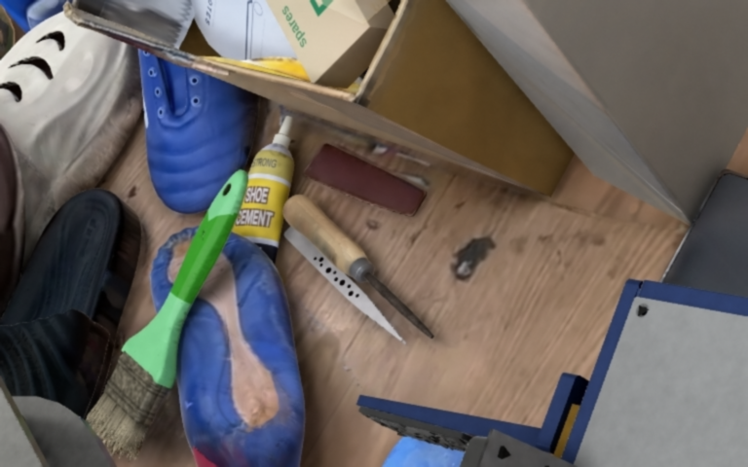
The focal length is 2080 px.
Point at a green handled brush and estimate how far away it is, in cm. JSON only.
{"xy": [124, 431], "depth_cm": 132.8}
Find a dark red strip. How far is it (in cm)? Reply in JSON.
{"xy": [365, 185], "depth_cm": 139.7}
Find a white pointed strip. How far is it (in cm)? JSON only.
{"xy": [335, 273], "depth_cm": 137.2}
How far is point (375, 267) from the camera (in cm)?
136.4
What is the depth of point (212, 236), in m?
1.334
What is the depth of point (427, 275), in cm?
134.0
